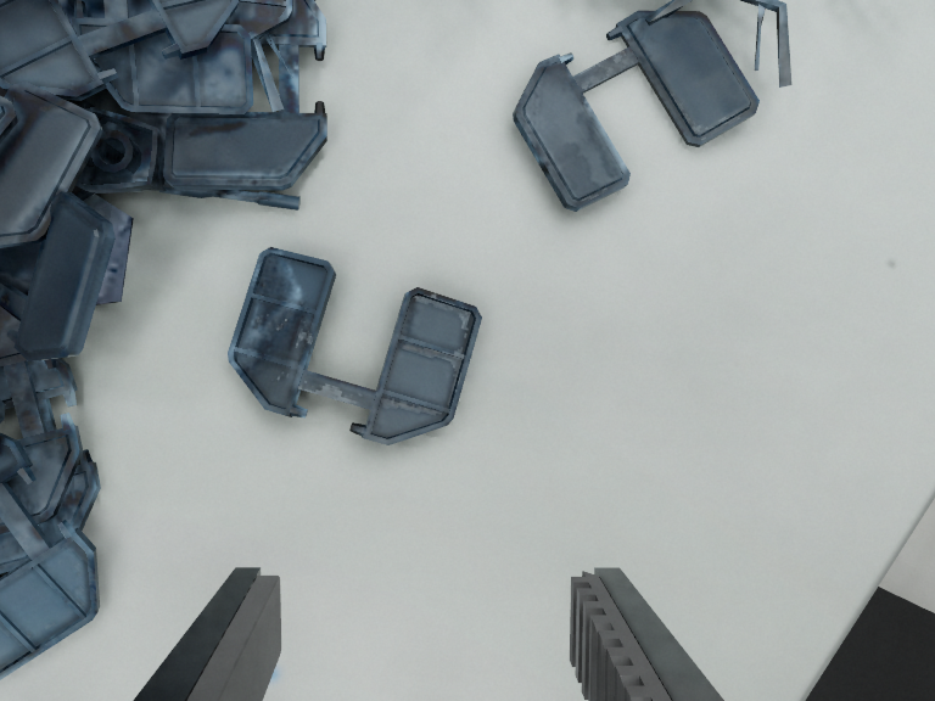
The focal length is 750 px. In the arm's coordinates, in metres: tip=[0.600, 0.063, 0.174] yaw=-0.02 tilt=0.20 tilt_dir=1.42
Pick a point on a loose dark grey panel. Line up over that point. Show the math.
Loose dark grey panel: pixel (676, 77)
Where the gripper would land: (416, 525)
Error right in the picture ≈ 0.075 m
Error up in the picture ≈ 0.127 m
Picture right, in the arm's axes = (cos(yaw), sin(yaw)) = (cos(-0.02), sin(-0.02)) = (1.000, -0.020)
Picture up, in the arm's axes = (-sin(yaw), cos(yaw)) = (0.020, 1.000)
Move = error right · picture right + error up · picture up = 0.075 · (1.000, -0.020) + 0.127 · (0.020, 1.000) = (0.078, 0.126) m
Goal = tip + move = (0.600, 0.063) + (0.078, 0.126) = (0.678, 0.189) m
Distance to move = √(0.078² + 0.126²) = 0.148 m
Lined up before moving (within 0.02 m)? 0.148 ≥ 0.02, so no
